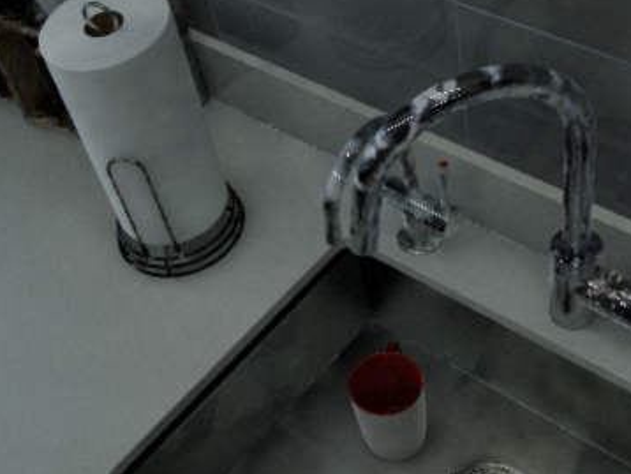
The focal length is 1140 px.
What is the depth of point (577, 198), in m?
1.082
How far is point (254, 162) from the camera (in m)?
1.487
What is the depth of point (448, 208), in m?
1.257
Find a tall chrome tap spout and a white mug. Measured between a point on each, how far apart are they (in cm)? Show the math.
Tall chrome tap spout: at (462, 90), depth ≈ 94.1 cm
White mug: at (385, 430), depth ≈ 129.9 cm
Offset across the image ≈ 33.3 cm
Depth offset = 129.9 − 94.1 = 35.8 cm
Straight-line distance = √(offset across the image² + depth offset²) = √(33.3² + 35.8²) = 48.9 cm
